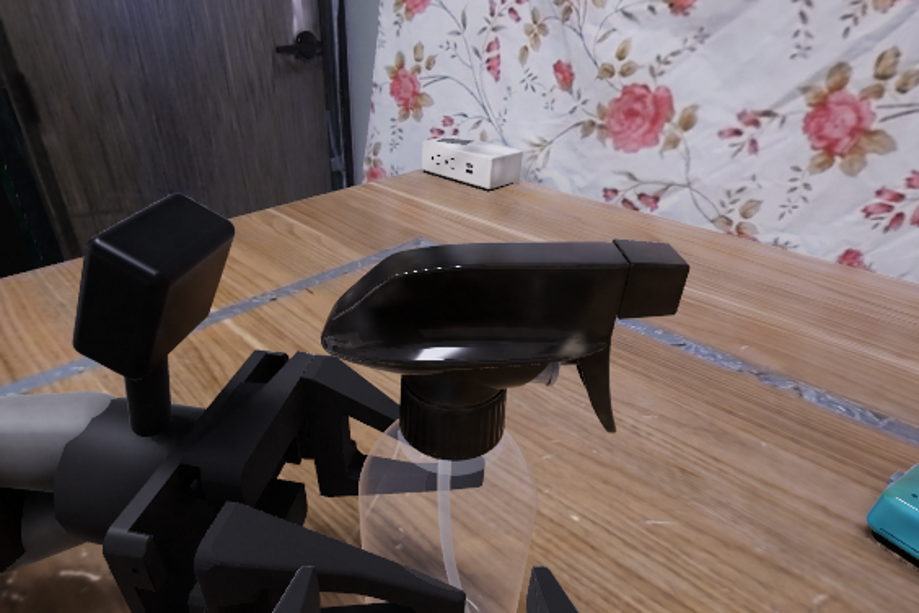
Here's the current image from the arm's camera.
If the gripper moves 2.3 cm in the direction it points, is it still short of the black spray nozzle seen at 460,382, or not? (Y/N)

Y

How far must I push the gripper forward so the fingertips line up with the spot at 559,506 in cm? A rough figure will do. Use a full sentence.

Along where the gripper points, the separation between its tips and the spot at 559,506 is 13 cm.

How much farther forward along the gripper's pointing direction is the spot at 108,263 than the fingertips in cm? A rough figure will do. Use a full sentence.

Moving straight along its axis, the tool tip reaches the level of the spot at 108,263 after 5 cm.

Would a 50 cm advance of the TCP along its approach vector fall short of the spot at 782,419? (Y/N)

N

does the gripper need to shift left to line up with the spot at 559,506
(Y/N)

N

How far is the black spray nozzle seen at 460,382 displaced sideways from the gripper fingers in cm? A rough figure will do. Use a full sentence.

Centering the tool tip on the black spray nozzle seen at 460,382 calls for a sideways translation of 1 cm to the right.

